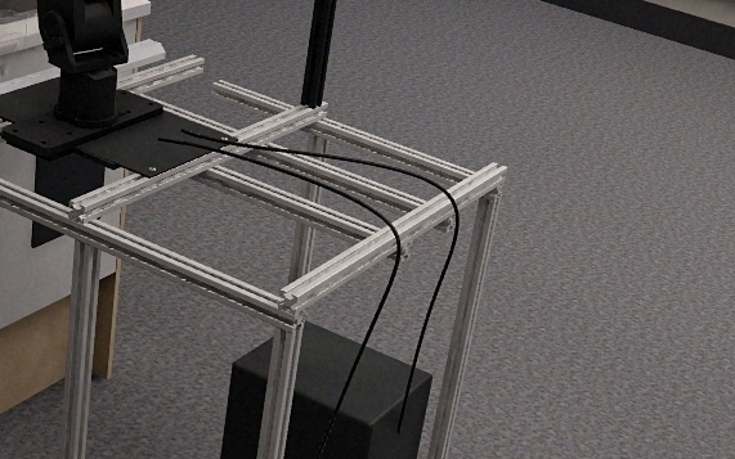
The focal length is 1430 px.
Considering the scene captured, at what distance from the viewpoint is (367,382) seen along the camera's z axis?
1782mm

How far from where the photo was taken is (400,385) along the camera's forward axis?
5.867ft

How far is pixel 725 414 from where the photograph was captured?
2.536 metres

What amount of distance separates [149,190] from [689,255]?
6.124 ft

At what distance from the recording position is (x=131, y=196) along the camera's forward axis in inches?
59.61

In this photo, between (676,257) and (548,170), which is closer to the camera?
(676,257)

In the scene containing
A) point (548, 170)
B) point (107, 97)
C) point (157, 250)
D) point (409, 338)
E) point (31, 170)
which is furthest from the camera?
point (548, 170)

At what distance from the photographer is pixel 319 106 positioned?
70.74 inches

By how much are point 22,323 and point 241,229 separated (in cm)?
79.5

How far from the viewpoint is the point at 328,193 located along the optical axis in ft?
10.329

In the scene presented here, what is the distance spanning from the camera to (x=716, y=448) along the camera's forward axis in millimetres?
2430

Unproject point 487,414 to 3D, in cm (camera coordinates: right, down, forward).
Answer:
(20.3, 31.4, 241.9)

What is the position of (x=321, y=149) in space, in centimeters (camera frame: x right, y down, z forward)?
(-5.9, -10.1, 181.8)

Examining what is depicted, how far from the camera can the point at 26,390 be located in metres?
2.253

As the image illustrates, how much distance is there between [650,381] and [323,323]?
0.608 m

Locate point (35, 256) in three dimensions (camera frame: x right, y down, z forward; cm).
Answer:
(-47.5, 3.9, 206.8)

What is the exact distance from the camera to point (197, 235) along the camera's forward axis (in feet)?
9.400

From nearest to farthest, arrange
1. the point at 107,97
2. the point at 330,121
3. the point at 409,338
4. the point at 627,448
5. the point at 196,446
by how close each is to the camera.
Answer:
the point at 107,97 < the point at 330,121 < the point at 196,446 < the point at 627,448 < the point at 409,338

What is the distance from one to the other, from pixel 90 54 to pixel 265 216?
140.6cm

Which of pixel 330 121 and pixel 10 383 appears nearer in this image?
pixel 330 121

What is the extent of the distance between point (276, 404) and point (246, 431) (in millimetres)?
423

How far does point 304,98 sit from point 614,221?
160.1 centimetres

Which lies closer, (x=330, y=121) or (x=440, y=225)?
(x=440, y=225)
